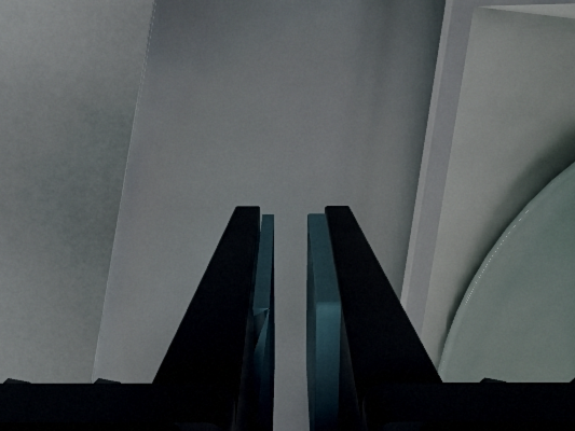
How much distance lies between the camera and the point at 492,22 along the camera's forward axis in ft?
0.905

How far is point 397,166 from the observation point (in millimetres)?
329

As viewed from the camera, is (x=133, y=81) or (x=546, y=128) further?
(x=133, y=81)

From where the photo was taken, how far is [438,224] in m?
0.293

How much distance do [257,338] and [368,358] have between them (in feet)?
0.065

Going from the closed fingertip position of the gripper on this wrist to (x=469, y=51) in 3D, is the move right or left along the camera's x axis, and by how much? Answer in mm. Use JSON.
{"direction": "right", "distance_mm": 66}

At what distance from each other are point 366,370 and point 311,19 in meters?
0.252

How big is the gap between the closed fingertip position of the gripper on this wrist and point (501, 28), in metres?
0.185

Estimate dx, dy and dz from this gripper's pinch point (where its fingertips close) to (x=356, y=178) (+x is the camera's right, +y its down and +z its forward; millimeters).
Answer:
(29, -29, 196)

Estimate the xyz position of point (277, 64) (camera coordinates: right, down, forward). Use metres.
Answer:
(-0.004, -0.062, 0.309)

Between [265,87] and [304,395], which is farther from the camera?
[304,395]

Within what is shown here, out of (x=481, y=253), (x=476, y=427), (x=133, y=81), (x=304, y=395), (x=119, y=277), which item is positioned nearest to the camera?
(x=476, y=427)

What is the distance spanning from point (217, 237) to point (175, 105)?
59 mm

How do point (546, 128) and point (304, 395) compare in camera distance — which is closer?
point (546, 128)

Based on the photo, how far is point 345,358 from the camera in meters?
0.083

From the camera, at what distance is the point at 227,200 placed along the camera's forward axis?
320 mm

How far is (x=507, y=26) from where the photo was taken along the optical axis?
0.277m

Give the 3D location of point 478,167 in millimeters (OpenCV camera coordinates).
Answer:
(74, -19, 290)

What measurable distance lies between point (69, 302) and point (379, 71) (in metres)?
0.430

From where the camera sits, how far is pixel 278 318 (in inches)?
13.31

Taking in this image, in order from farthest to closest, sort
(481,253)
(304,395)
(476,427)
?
(304,395)
(481,253)
(476,427)

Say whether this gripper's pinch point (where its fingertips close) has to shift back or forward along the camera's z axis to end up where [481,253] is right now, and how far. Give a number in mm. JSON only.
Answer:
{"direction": "forward", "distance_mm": 168}

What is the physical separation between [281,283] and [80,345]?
0.387 m

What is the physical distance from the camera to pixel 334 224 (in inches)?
4.63

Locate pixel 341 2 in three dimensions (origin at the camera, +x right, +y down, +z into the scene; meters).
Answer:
(0.022, -0.087, 0.307)

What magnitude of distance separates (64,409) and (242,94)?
0.258m

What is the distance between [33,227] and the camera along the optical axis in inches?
24.91
